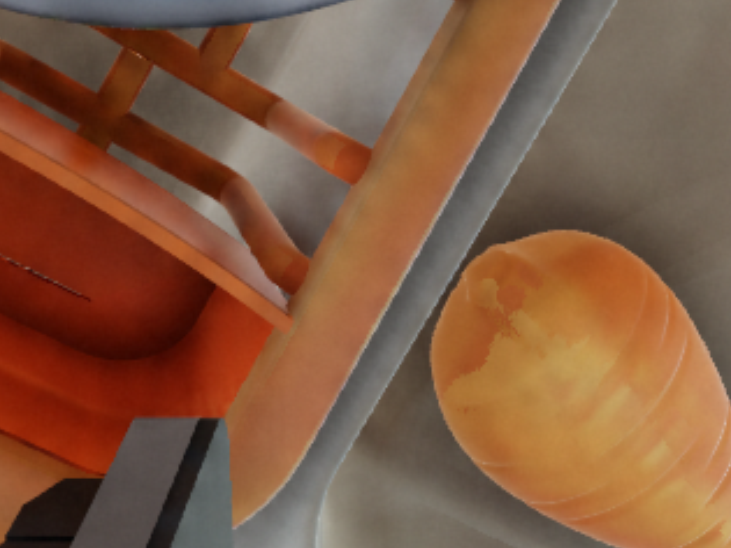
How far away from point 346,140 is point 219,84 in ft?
0.106

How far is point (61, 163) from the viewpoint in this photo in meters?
0.183

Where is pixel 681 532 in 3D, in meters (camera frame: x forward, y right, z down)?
(0.255, 0.040, 0.033)

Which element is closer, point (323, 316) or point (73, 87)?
point (323, 316)

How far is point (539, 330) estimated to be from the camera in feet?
0.780

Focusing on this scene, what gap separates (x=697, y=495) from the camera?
252 millimetres

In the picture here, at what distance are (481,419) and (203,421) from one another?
9.3 centimetres

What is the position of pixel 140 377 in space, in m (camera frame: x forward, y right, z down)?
(0.217, -0.024, 0.011)

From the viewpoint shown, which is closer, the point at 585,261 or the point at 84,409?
the point at 84,409

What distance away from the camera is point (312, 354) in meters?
0.189

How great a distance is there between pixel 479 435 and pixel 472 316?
0.047 ft

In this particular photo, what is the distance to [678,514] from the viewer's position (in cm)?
25.2

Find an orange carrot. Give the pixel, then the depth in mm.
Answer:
(606, 409), 240 mm

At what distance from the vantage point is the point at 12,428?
193mm

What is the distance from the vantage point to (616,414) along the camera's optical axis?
24.0 cm

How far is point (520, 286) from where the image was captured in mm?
241

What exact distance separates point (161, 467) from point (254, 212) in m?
0.065
